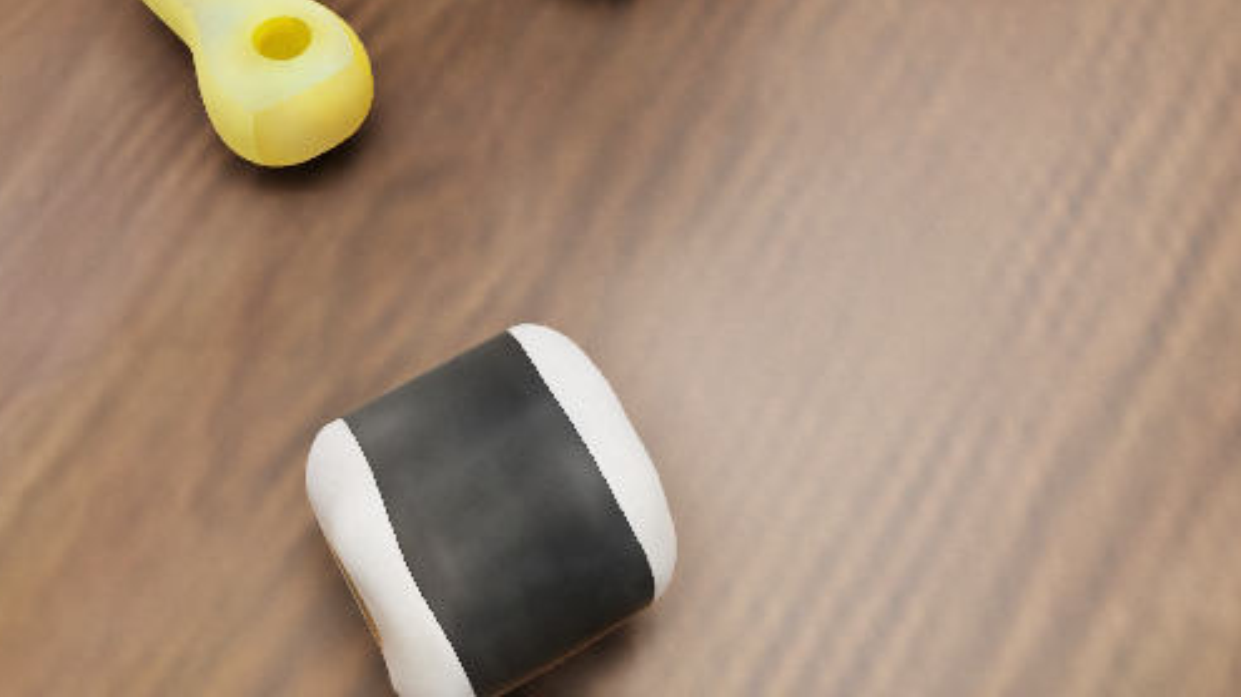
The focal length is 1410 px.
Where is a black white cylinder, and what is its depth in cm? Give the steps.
Pixel: (497, 532)
Edge pixels: (351, 591), (638, 440)
Span in pixels = √((638 - 351)² + (591 - 440)²) = 324 px
Actual span ≈ 3.5 cm
Depth = focal length · actual span / span in pixels = 1410 · 3.5 / 324 = 15.2 cm
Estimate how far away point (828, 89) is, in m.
0.22
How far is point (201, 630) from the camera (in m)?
0.17
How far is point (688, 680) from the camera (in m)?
0.18
